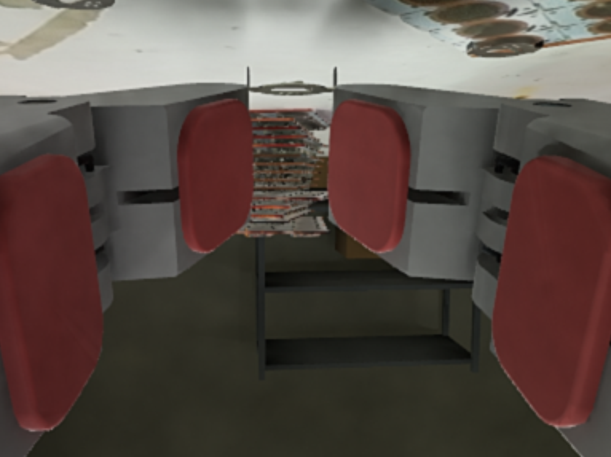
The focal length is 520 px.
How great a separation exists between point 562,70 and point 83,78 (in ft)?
0.661

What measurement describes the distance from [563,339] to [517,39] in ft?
0.403

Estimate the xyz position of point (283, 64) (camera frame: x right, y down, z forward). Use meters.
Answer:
(-0.009, -0.063, 0.198)

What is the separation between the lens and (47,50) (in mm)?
172

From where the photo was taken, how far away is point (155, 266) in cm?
10.2

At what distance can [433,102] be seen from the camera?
0.329 feet

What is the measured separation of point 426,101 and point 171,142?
50mm

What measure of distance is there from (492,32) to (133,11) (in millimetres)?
98

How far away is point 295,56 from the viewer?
0.185 m

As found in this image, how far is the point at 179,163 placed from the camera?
0.098 metres

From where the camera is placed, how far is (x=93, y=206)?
0.286ft

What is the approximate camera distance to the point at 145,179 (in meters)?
0.096

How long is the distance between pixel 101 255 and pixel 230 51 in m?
0.104

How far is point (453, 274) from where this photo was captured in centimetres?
10.6

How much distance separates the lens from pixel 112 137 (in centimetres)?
9.2

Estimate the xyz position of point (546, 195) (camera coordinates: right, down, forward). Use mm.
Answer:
(28, -4, 63)

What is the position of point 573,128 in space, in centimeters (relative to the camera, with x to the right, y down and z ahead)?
(3.3, -1.2, 6.6)
